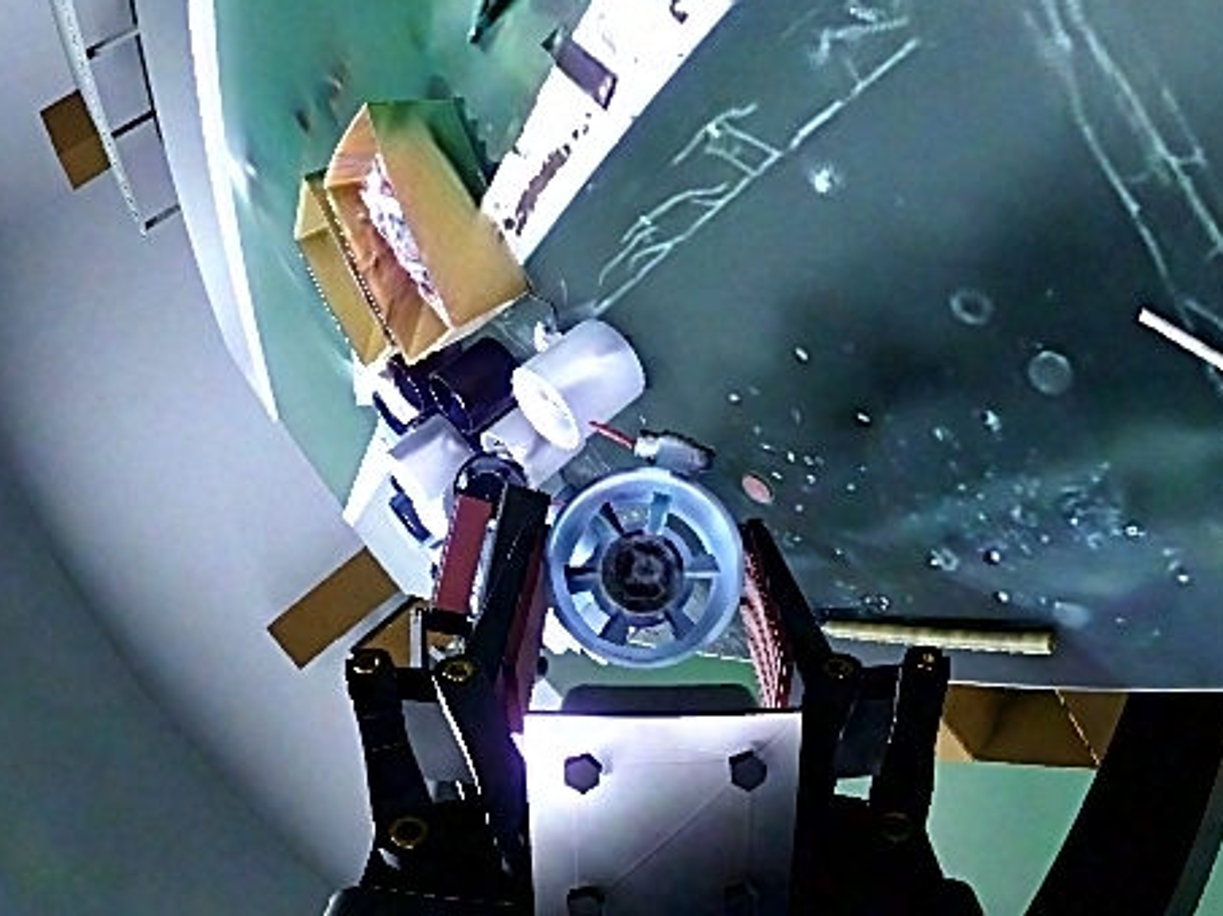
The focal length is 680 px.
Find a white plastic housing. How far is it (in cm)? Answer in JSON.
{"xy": [579, 390], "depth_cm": 36.9}
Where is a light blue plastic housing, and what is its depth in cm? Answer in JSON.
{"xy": [635, 574], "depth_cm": 20.1}
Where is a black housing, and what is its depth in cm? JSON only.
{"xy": [490, 387], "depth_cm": 49.8}
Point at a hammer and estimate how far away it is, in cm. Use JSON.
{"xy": [1027, 636], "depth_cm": 27.7}
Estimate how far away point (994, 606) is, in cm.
29.6
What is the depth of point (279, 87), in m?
0.587
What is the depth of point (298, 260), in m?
0.896
